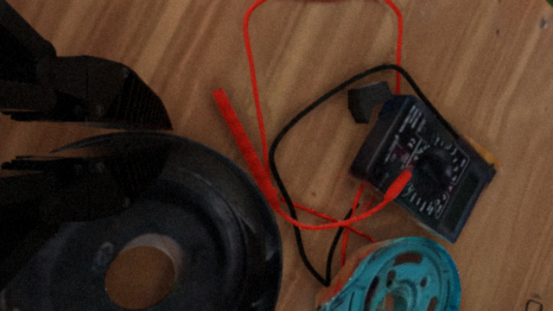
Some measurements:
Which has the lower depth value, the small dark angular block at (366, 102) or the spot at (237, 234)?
The spot at (237, 234)
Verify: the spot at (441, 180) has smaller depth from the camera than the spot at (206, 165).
No
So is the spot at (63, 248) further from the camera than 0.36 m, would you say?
No
